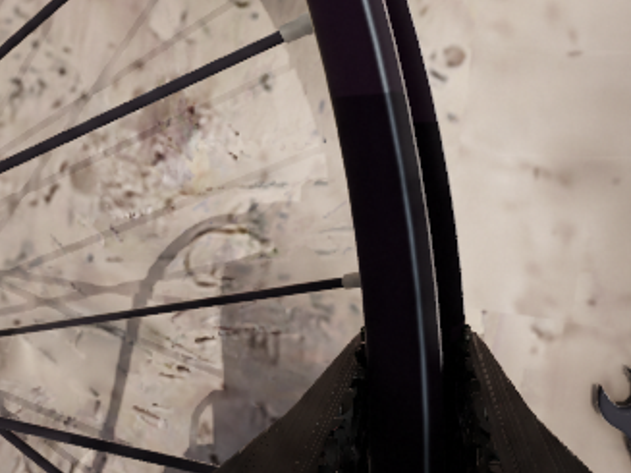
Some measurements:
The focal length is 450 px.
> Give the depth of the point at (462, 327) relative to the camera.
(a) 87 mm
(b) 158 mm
(a) 87 mm
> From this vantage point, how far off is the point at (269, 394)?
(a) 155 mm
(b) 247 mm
(b) 247 mm
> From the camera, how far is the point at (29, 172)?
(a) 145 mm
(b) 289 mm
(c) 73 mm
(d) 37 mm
(b) 289 mm
